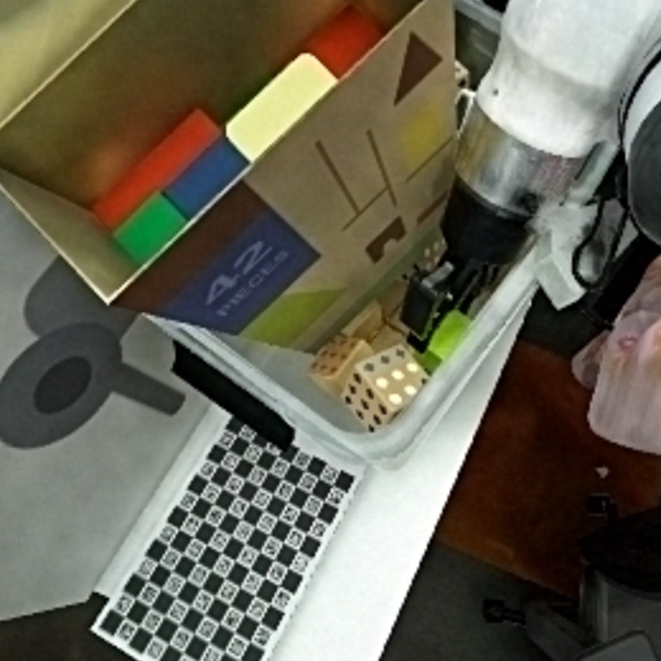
How far off is the long red block at (191, 130) from whoever took this picture?
Approximately 32.6cm.
So which is further, the surface at (232, 532) or the surface at (1, 283)?
It would be the surface at (232, 532).
For this photo, is the surface at (161, 438) or the surface at (263, 336) closer to the camera?
The surface at (263, 336) is closer to the camera.
What depth does the camera see the checkerboard calibration board at (247, 504) at?
57.7cm.
